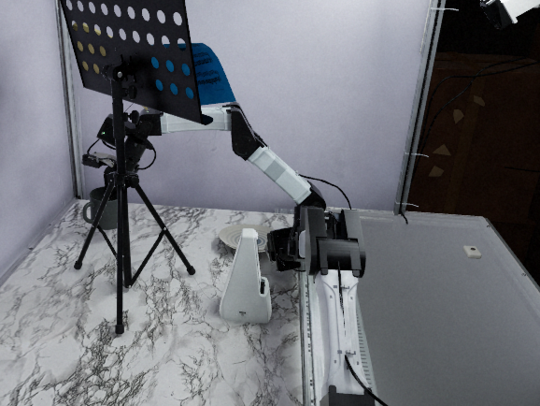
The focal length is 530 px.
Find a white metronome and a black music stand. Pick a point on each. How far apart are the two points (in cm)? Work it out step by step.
White metronome: pixel (250, 305), depth ≈ 114.0 cm
Black music stand: pixel (130, 57), depth ≈ 104.2 cm
Difference across the image ≈ 55.9 cm
Depth difference = 114.0 - 104.2 = 9.8 cm
Straight-line distance = sqrt(difference across the image^2 + depth difference^2) = sqrt(55.9^2 + 9.8^2) = 56.8 cm
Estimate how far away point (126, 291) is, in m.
1.255
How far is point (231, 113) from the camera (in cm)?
131.3
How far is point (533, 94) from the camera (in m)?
1.949
